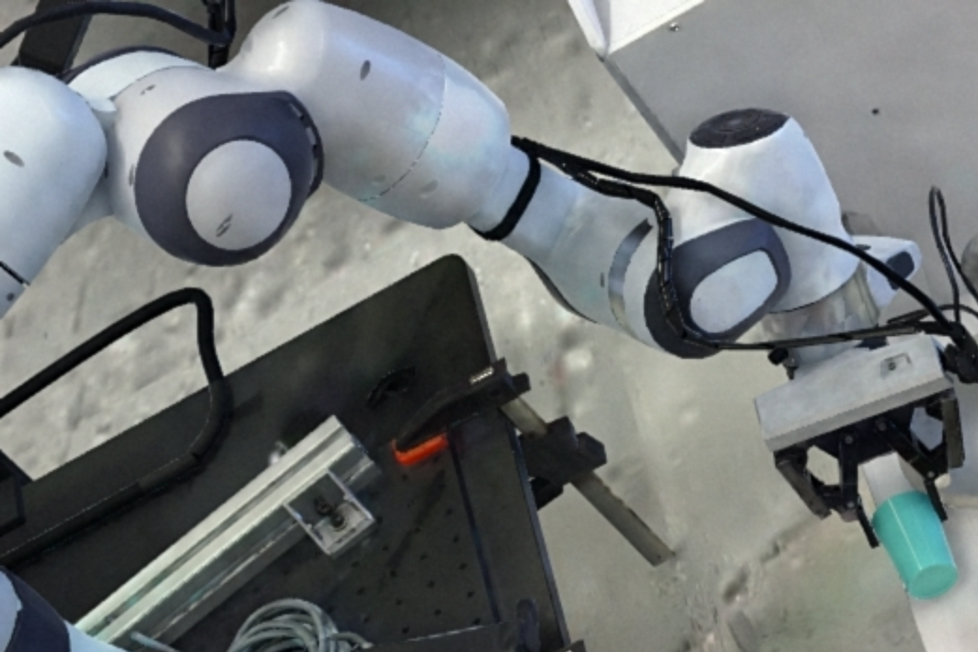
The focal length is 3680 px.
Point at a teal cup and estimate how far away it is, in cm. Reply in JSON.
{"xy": [905, 515], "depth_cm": 266.8}
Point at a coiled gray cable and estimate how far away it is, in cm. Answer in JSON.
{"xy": [248, 643], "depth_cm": 247.2}
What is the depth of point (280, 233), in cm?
225.0
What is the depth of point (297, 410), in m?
2.626
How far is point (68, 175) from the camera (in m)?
2.220
